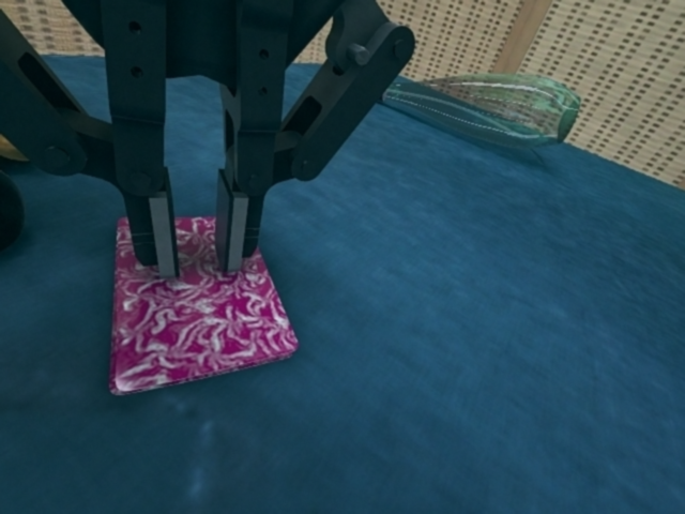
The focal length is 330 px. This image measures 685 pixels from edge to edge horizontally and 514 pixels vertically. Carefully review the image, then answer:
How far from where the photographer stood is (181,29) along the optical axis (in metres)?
0.082

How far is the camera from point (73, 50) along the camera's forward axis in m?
0.538

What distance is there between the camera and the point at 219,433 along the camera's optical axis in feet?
0.323

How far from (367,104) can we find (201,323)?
0.097 m

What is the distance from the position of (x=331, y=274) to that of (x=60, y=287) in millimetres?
107

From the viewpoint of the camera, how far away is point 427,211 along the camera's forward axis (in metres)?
0.250

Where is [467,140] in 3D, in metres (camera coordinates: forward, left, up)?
(0.451, -0.168, 0.157)

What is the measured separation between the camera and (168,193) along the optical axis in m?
0.109

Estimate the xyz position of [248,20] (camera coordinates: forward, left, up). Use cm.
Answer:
(8.1, 2.3, 5.7)

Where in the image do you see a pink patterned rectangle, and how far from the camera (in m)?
[233, 368], 0.114 m

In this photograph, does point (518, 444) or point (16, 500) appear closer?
point (16, 500)

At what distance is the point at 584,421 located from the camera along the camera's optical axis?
137 mm

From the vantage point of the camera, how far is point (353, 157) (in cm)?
29.5

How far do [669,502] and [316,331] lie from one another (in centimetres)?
14.0

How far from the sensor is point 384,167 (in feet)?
0.973

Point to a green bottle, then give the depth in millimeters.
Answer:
(473, 109), 430 millimeters

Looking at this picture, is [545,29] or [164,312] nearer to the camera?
[164,312]

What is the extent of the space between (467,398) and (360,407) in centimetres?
4.5

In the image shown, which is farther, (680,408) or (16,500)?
(680,408)
